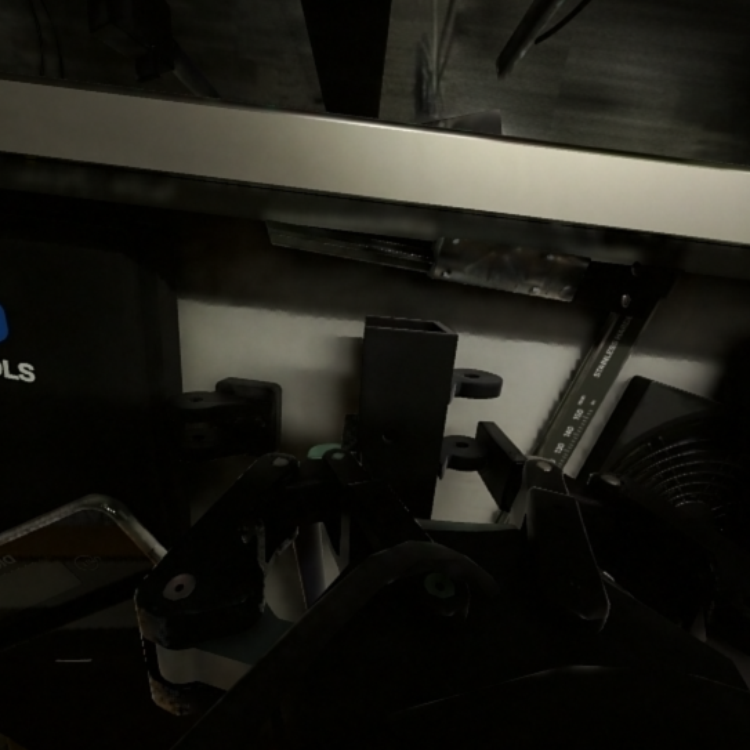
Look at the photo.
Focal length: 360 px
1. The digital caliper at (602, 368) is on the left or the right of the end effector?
right
